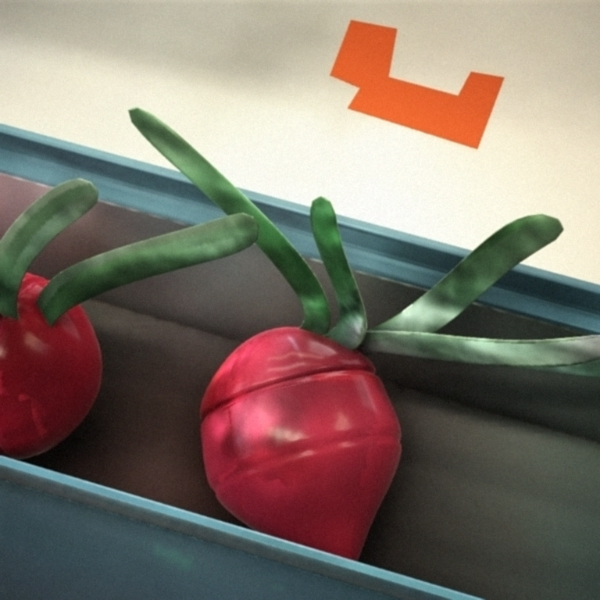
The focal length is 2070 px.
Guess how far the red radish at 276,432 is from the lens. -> 50cm
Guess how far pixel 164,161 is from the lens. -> 155cm
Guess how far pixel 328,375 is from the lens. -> 51cm
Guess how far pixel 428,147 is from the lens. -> 157cm
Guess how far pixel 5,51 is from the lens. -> 162cm
